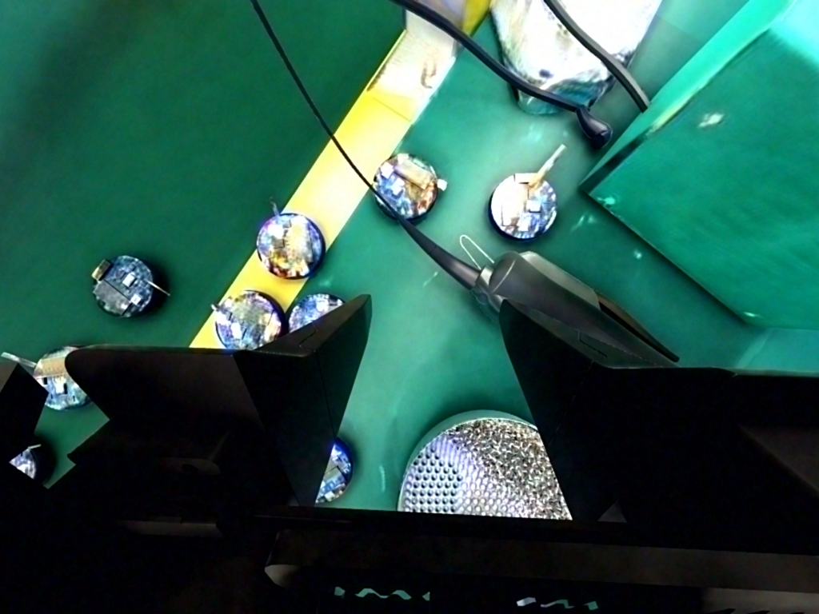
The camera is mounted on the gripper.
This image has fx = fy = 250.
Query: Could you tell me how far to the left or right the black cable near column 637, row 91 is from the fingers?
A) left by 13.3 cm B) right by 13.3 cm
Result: B
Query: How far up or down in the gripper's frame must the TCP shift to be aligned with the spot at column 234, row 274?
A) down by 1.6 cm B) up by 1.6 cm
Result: A
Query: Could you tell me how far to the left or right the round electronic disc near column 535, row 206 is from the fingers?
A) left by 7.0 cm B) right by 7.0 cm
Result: B
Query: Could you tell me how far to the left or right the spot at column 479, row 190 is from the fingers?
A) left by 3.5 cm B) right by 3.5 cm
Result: B
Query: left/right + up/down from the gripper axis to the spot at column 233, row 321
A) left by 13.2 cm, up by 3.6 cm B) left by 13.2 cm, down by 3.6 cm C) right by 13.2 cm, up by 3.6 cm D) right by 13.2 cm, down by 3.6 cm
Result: B
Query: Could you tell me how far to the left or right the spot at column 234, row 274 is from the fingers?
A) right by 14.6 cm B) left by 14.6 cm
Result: B
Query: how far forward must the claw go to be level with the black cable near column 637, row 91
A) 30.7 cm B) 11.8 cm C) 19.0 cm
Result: B
